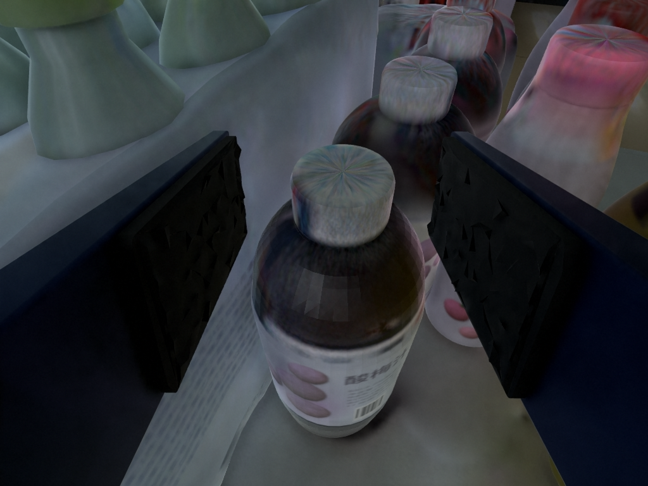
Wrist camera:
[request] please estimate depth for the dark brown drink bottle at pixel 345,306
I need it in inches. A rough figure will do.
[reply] 5 inches.
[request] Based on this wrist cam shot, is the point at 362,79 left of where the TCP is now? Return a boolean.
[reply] False
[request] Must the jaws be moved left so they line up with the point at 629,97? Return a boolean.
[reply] False
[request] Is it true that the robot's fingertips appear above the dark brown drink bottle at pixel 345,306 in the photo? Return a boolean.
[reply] True.
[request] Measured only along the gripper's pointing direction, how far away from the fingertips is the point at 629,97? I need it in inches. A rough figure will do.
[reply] 2 inches.
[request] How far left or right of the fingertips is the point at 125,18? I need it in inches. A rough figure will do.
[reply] Left by 4 inches.
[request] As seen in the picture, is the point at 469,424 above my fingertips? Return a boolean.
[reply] False.
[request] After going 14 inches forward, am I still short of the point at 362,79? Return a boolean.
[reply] False
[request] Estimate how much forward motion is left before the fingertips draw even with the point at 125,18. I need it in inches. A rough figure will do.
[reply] 4 inches.
